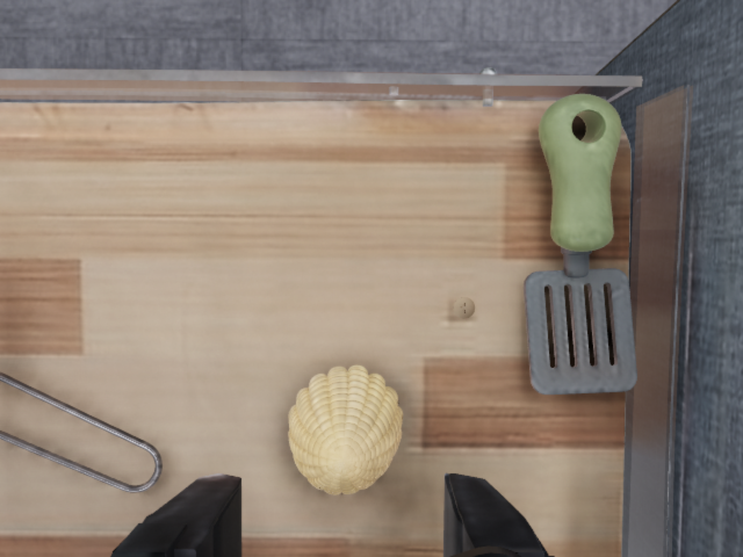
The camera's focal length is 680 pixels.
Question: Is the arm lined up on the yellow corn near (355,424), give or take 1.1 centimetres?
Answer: No

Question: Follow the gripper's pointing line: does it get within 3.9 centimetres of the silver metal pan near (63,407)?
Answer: No

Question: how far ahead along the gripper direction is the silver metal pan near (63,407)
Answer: 3.6 centimetres

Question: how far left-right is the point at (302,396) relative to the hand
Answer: 1.4 centimetres to the left

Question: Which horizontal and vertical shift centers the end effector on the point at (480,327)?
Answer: 4.3 centimetres to the right / 4.4 centimetres up

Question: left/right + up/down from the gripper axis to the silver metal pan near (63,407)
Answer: 9.0 centimetres to the left / 1.9 centimetres up

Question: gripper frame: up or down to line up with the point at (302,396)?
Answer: Up

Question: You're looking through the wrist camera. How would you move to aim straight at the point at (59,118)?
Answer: 9.0 centimetres to the left / 11.0 centimetres up

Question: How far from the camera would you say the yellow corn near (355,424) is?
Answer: 18.6 centimetres

